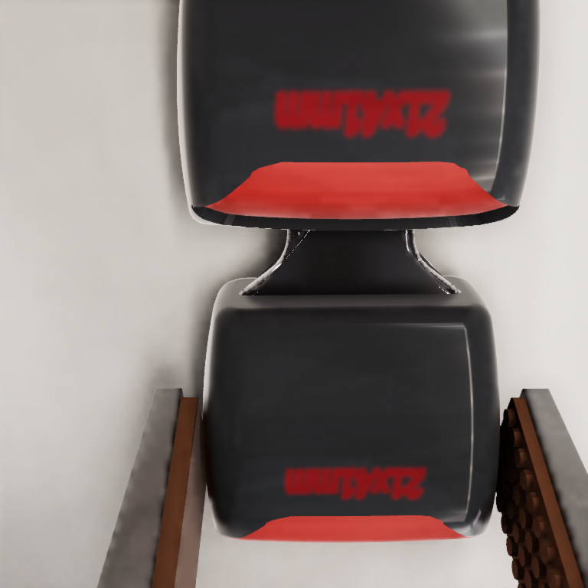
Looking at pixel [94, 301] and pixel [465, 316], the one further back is pixel [94, 301].
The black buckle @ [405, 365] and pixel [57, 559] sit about 3.8 inches from each other.
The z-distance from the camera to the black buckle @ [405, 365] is 4.1 inches.
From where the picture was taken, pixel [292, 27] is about 3.3 inches away.
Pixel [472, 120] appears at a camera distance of 3.4 inches.
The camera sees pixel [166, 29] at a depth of 4.5 inches.
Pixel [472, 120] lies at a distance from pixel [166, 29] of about 2.2 inches.
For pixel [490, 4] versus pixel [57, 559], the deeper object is pixel [57, 559].
